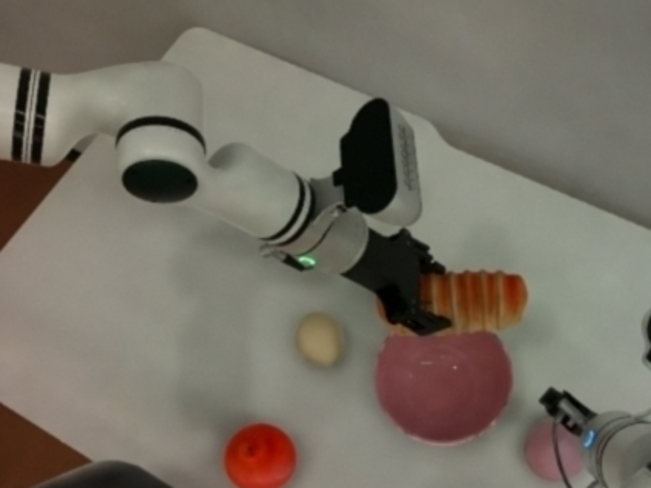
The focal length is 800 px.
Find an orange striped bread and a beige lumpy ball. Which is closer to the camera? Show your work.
Orange striped bread: pixel (453, 301), depth ≈ 75.6 cm
Beige lumpy ball: pixel (326, 336), depth ≈ 90.6 cm
Comparison: 75.6 < 90.6
Closer to the camera: orange striped bread
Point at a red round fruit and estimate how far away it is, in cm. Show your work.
Pixel: (264, 453)
Opposite edges: (224, 458), (296, 458)
Size in pixels = 296 - 224 = 72 px
Actual size ≈ 7.7 cm
Distance from the camera = focal length * actual size / size in pixels = 800 * 7.7 / 72 = 85.6 cm
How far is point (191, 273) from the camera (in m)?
1.01
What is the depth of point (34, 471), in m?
1.70
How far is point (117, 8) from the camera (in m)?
1.27
